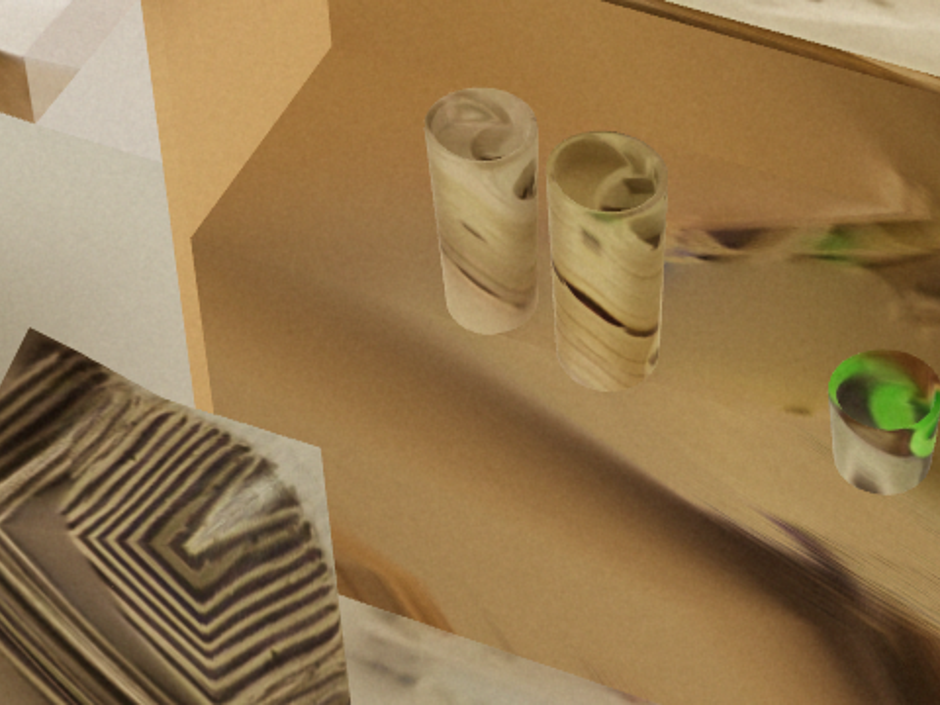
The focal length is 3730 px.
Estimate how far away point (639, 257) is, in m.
2.976
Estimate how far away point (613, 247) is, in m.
2.961
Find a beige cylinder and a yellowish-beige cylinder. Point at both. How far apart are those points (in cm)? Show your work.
Beige cylinder: at (500, 204), depth ~ 302.8 cm
Yellowish-beige cylinder: at (600, 329), depth ~ 302.9 cm
Gap in the image plane ~ 13.0 cm
Depth gap = 302.9 - 302.8 = 0.1 cm
Straight-line distance = sqrt(gap in the image plane**2 + depth gap**2) = sqrt(13.0**2 + 0.1**2) = 13.0 cm
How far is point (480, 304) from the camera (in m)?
3.106
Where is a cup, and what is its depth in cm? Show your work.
Location: (907, 406)
Edges: (886, 348), (886, 495)
Size in pixels = 495 - 348 = 147 px
Physical size ~ 11.8 cm
Depth = focal length * physical size / size in pixels = 3730 * 11.8 / 147 = 299.4 cm
